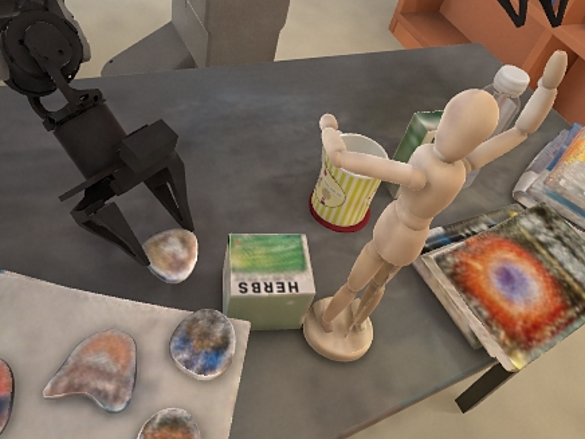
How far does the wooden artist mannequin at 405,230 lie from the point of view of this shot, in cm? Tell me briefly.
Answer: Somewhere near 39.6 centimeters.
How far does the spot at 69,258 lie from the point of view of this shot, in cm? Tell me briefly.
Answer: Somewhere near 56.5 centimeters.
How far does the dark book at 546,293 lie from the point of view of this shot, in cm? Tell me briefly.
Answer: Somewhere near 60.1 centimeters.
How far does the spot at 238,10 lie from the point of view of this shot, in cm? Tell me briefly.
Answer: Somewhere near 101.1 centimeters.
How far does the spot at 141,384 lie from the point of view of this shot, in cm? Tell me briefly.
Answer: Somewhere near 41.7 centimeters.
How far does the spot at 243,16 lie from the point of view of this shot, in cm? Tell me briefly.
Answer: Somewhere near 102.9 centimeters.
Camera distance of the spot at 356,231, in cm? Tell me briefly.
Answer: Roughly 67.2 centimeters.
